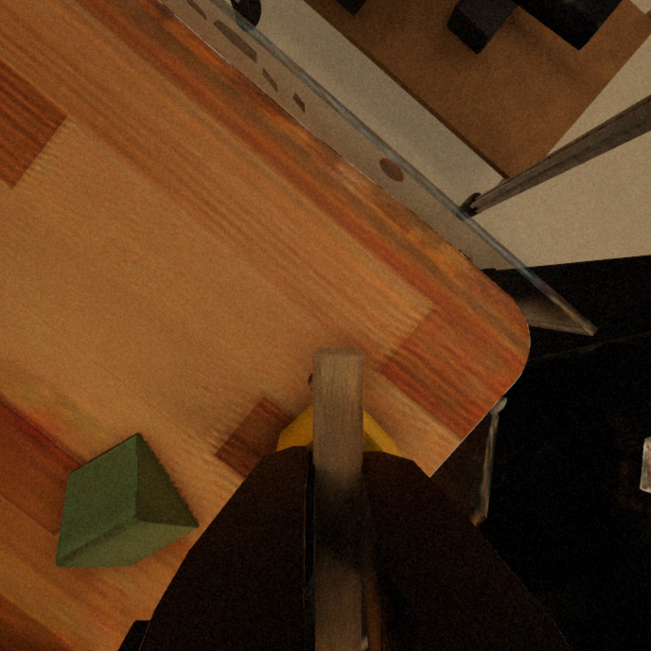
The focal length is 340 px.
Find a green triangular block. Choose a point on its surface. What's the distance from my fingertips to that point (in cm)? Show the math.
Where the fingertips would meet: pixel (336, 493), depth ≈ 7.7 cm
Green triangular block: pixel (128, 499), depth ≈ 10.2 cm
Ahead = object depth - fingertip depth = 10.2 - 7.7 = 2.5 cm
Right of the fingertips ≈ -6.2 cm
Down from the fingertips ≈ 1.5 cm
Straight-line distance = √(ahead² + right² + down²) = √(2.5² + (-6.2)² + 1.5²) = 6.9 cm
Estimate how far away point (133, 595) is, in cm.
12.2
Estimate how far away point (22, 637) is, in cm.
12.3
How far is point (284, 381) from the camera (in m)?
0.116
